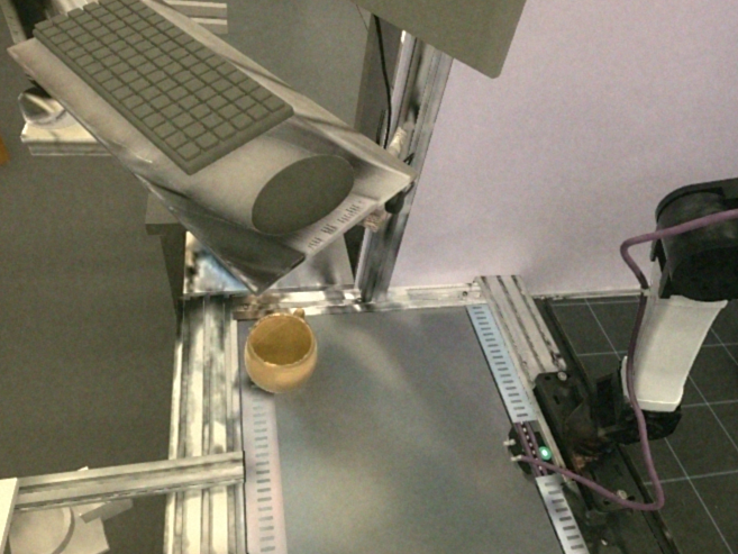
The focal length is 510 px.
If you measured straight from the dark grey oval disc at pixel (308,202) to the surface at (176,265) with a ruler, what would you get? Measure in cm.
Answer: Looks like 66.5 centimeters.
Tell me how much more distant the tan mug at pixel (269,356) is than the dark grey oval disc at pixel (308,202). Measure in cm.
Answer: Approximately 34.3 centimeters.
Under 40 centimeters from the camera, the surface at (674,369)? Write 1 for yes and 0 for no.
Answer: 0
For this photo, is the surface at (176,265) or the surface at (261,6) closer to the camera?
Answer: That's the surface at (176,265).
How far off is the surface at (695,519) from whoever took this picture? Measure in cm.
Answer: Close to 69.7 centimeters.
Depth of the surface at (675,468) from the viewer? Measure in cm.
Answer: Its depth is about 74.3 centimeters.
